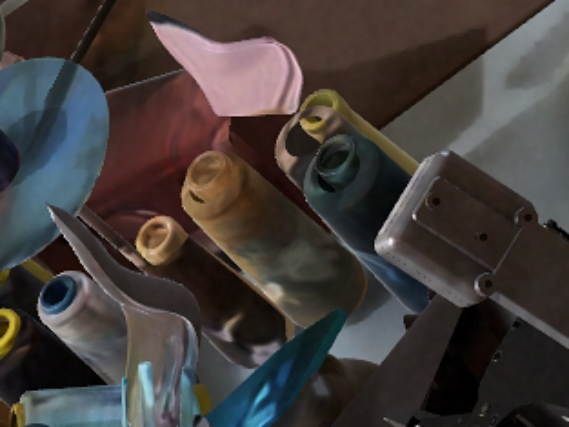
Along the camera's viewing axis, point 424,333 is 6 ft out.
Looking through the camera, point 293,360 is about 6 ft away.
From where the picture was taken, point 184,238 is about 7 ft away.
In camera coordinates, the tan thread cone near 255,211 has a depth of 7 ft.
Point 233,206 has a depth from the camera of 7 ft.
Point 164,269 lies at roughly 7 ft from the camera.
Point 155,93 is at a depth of 7 ft.
